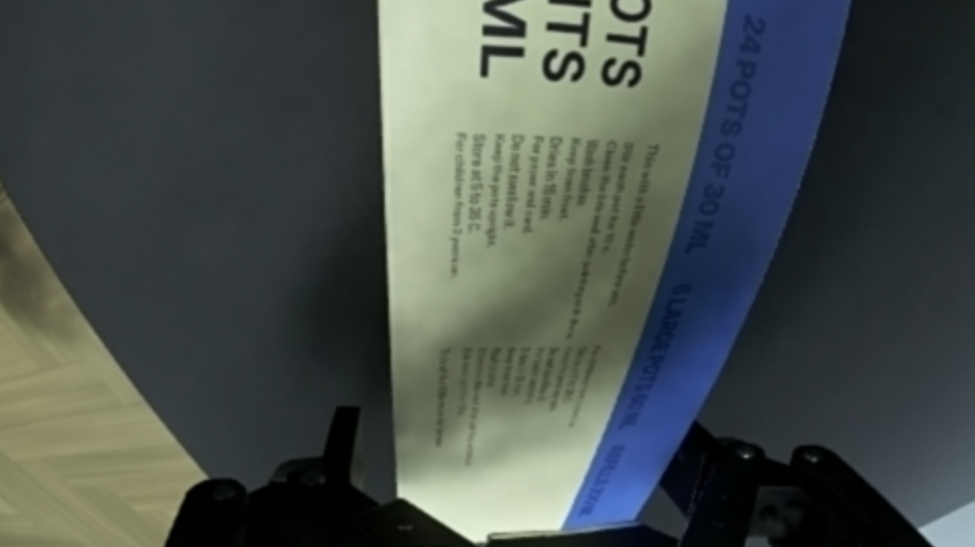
1. How far left or right of the fingertips is the spot at column 967, row 464?
(A) 15.4 inches to the left
(B) 15.4 inches to the right
(B) 15.4 inches to the right
2. How much more must the gripper move forward for its fingers to be level with the spot at column 967, row 464?
(A) 3.8 inches
(B) 2.1 inches
(B) 2.1 inches
3. Along the gripper's pointing direction, how far is the fingertip plane from the spot at column 910, row 448?
(A) 1.4 inches
(B) 0.7 inches
(A) 1.4 inches
4. Say how the jaws should travel, in their own frame, to arrive at the spot at column 222, row 381.
(A) 3.5 inches to the left, 0.4 inches up, 0.2 inches forward
(B) 3.5 inches to the right, 0.4 inches up, 0.2 inches forward
(A) 3.5 inches to the left, 0.4 inches up, 0.2 inches forward
5. Gripper-to-spot at column 910, row 448 alignment offset, please.
(A) 10.4 inches to the left, 2.2 inches up
(B) 10.4 inches to the right, 2.2 inches up
(C) 10.4 inches to the left, 2.2 inches down
(D) 10.4 inches to the right, 2.2 inches down
(D) 10.4 inches to the right, 2.2 inches down
